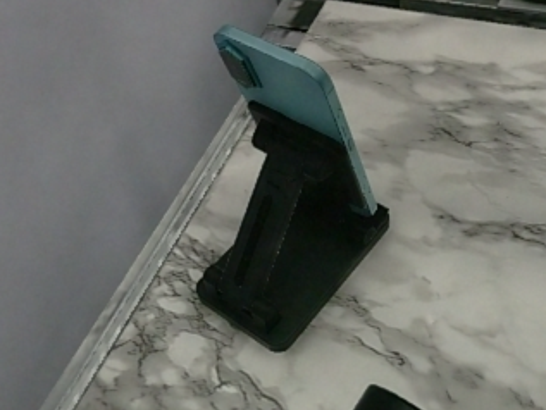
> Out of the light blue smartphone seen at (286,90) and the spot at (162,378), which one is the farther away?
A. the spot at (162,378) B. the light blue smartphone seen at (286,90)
A
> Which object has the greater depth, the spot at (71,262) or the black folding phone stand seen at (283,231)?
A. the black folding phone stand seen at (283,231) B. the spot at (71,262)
B
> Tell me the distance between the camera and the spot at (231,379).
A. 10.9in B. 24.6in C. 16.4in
C
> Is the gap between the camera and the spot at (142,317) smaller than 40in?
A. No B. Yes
B
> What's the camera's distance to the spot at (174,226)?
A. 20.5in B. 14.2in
A
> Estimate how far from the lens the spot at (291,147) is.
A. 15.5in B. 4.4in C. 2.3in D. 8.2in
A
